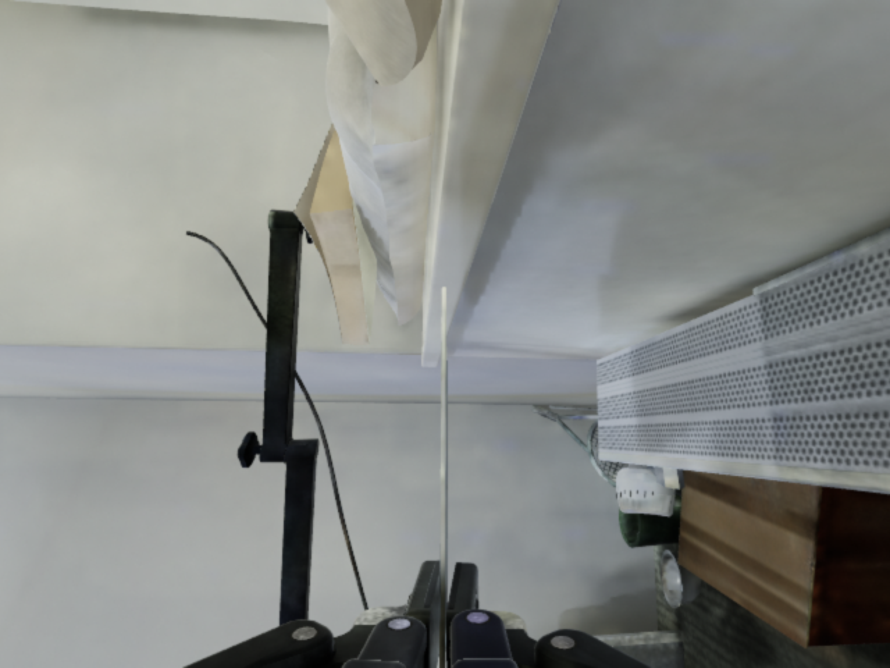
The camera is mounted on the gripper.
(1) Distance between end-effector fingertips and the book at <351, 290>? Tell me briefly.
Solution: roughly 32 cm
